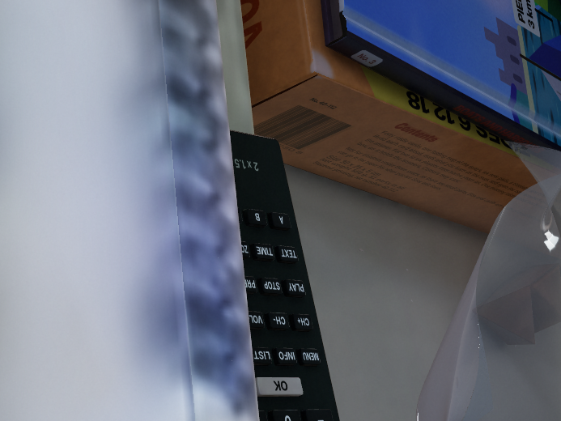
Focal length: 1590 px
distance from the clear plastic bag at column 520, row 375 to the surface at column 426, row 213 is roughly 14.6 centimeters
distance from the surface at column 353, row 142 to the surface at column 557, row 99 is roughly 9.9 centimeters
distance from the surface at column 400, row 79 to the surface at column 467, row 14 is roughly 5.6 centimeters
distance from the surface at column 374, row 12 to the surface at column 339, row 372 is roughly 12.6 centimeters
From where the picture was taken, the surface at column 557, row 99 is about 61.1 centimeters away.
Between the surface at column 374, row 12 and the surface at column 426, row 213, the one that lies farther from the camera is the surface at column 426, row 213.
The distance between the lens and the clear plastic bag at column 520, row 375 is 49.8 centimeters.
